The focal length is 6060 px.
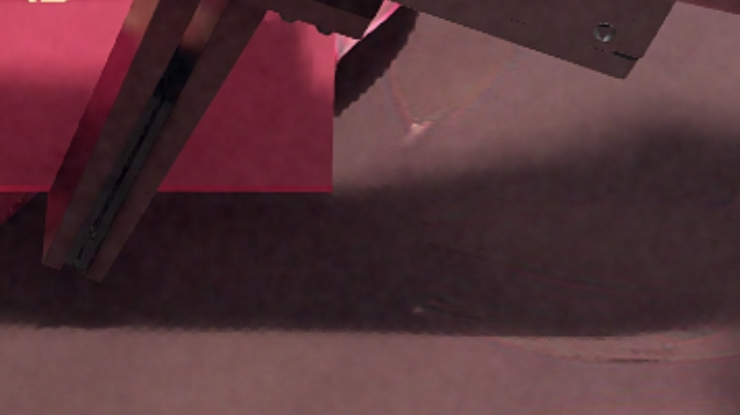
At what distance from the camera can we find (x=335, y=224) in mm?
1335

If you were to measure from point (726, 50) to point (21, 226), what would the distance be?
0.178 m

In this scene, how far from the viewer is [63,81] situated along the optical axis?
4.350ft

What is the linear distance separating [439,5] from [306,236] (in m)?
0.121

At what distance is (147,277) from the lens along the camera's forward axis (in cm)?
131.6

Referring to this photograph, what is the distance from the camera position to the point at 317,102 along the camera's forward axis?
4.337 feet

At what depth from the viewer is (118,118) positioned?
4.123 feet

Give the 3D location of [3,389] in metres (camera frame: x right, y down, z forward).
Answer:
(-0.077, 0.038, 1.275)

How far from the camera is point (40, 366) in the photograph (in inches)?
50.52

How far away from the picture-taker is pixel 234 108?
1.320m

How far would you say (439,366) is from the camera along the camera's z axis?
1.281 metres

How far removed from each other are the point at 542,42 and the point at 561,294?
0.095m

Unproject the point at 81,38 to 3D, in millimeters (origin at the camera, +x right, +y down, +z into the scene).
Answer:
(-64, -37, 1336)

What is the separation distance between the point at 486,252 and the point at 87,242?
0.095 m

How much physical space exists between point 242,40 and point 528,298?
0.337ft

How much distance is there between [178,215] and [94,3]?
0.051m

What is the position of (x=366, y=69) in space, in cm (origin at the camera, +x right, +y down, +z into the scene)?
(-0.1, -3.2, 139.9)

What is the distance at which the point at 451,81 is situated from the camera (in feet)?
4.570
